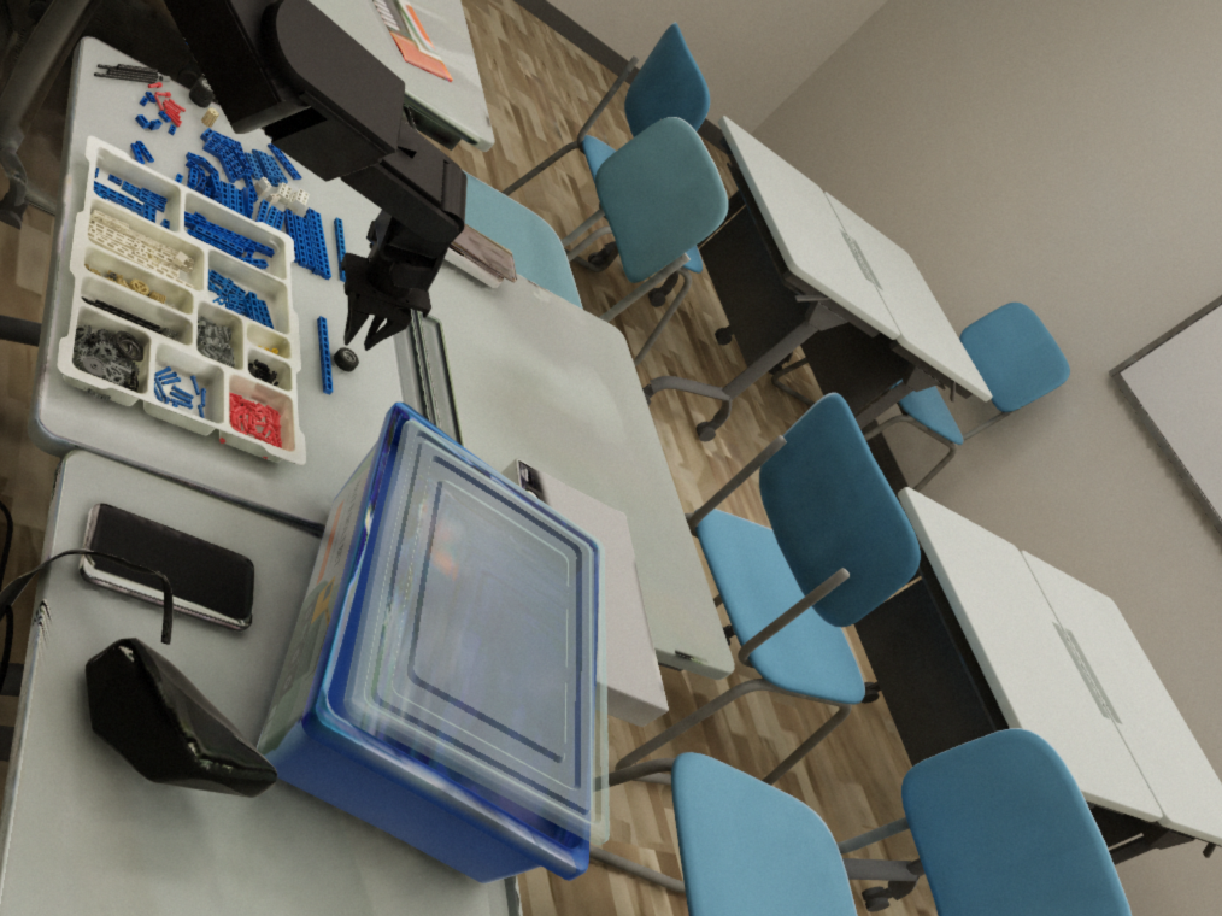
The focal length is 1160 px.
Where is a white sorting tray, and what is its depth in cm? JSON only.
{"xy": [156, 345], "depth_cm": 118.7}
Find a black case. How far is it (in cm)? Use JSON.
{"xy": [151, 705], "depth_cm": 86.6}
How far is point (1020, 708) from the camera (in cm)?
221.0
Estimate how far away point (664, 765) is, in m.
1.87
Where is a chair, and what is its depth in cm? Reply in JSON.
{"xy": [811, 559], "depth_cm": 210.3}
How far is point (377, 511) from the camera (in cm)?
113.6
